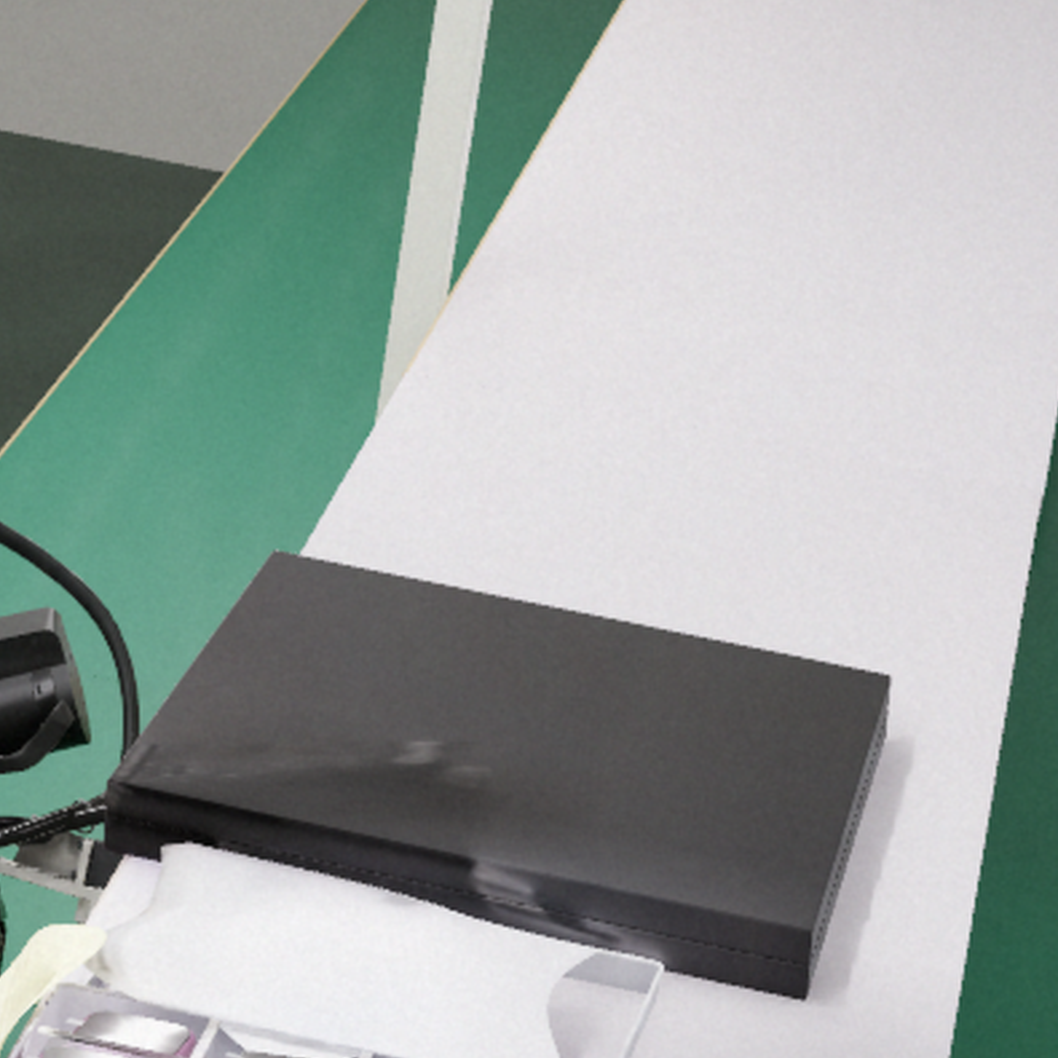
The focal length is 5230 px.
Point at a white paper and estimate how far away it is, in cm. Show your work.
Location: (338, 1003)
Opposite edges: (123, 923), (548, 1024)
Size in the image = √((548 - 123)² + (1024 - 923)²) = 437 px
Actual size ≈ 20.7 cm
Depth = focal length × actual size / size in the image = 5230 × 20.7 / 437 = 247.7 cm
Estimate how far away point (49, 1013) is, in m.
2.350
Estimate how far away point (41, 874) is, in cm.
273.4
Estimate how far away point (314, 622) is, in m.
2.809
